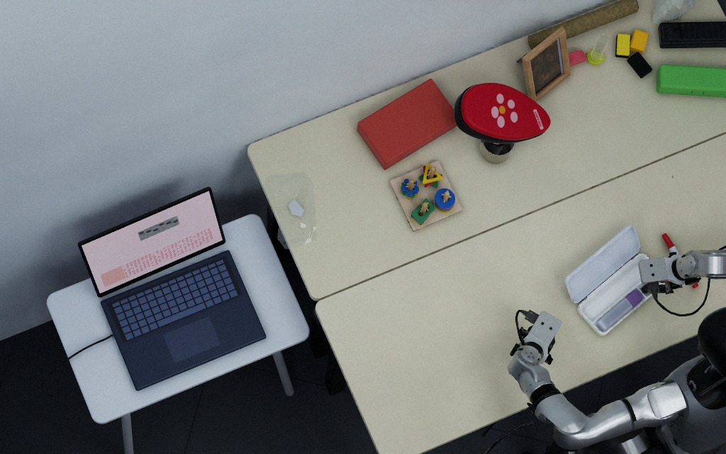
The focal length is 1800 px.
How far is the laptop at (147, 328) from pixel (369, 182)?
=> 0.59 m
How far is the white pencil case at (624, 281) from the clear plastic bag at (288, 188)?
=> 0.77 m
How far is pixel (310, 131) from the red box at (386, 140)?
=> 0.18 m
